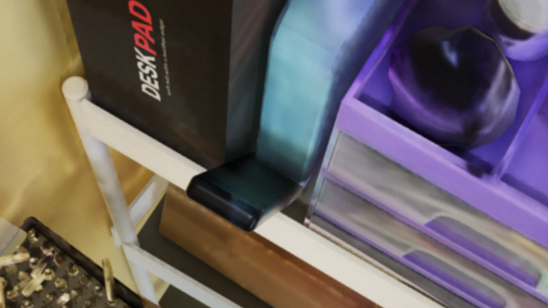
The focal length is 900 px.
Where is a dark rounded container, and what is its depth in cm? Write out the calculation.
Position in the image: (473, 105)
Opposite edges: (392, 90), (518, 87)
Size in the image = √((518 - 392)² + (90 - 87)²) = 126 px
Actual size ≈ 5.6 cm
Depth = focal length · actual size / size in the image = 900 · 5.6 / 126 = 40.0 cm
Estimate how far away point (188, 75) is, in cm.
43.0
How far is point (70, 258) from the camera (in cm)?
55.4
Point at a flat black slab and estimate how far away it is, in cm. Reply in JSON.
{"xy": [249, 205], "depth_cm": 44.5}
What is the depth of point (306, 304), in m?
0.772
